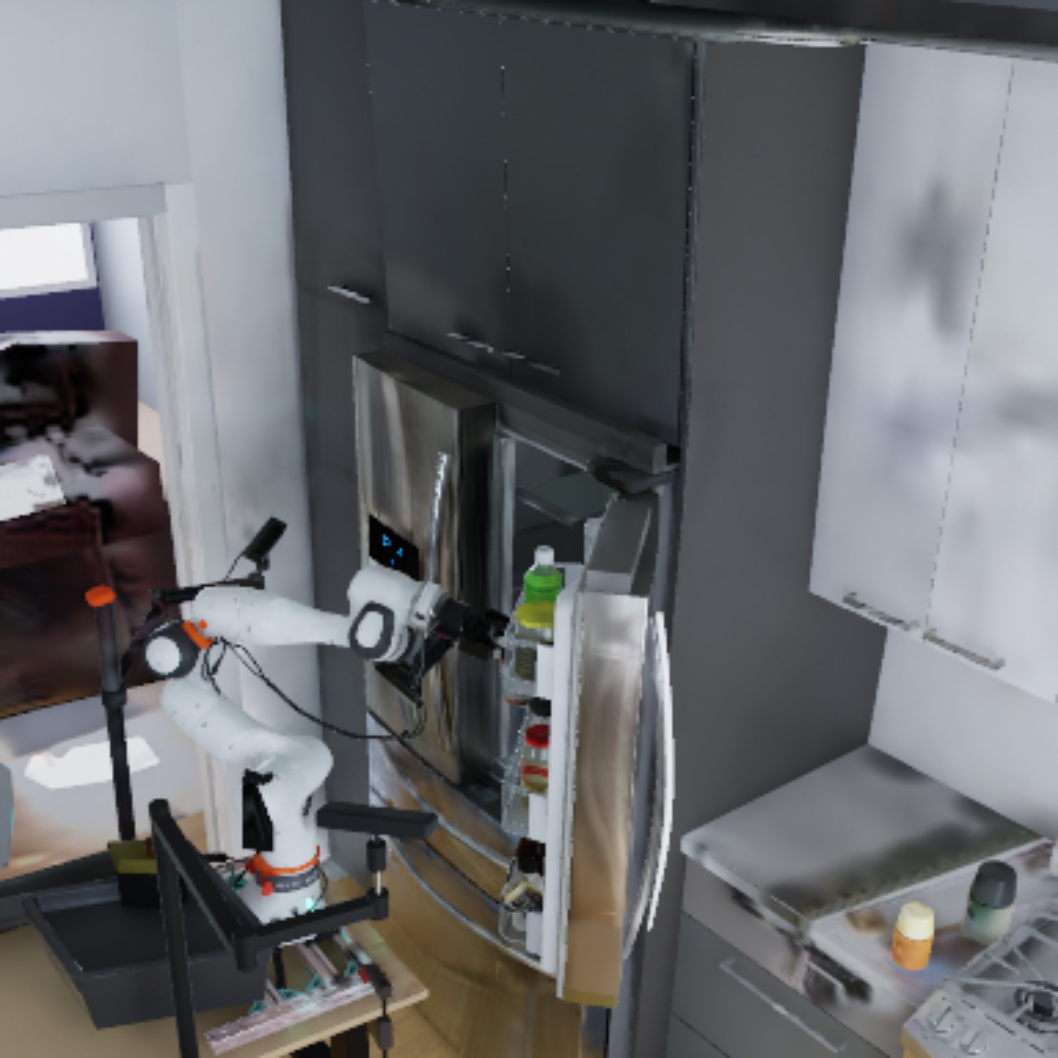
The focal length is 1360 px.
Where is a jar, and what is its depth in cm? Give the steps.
Position in the image: (996, 888)
Opposite edges: (980, 941), (1000, 862)
Span in the image = sqrt((1000 - 980)^2 + (941 - 862)^2) = 81 px
Real span ≈ 16.4 cm
Distance from the camera = focal length * real span / span in the image = 1360 * 16.4 / 81 = 275.4 cm
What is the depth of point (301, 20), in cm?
298.9
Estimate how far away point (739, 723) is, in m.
2.958
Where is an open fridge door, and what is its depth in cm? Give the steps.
Position in the image: (568, 927)
Opposite edges: (582, 1002), (592, 518)
Span in the image = sqrt((592 - 582)^2 + (1002 - 518)^2) = 484 px
Real span ≈ 89.6 cm
Distance from the camera = focal length * real span / span in the image = 1360 * 89.6 / 484 = 251.8 cm
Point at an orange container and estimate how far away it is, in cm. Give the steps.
Position in the image: (910, 943)
Opposite edges: (906, 969), (920, 902)
Span in the image = sqrt((920 - 906)^2 + (969 - 902)^2) = 68 px
Real span ≈ 13.4 cm
Distance from the camera = focal length * real span / span in the image = 1360 * 13.4 / 68 = 268.0 cm
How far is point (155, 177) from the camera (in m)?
3.006
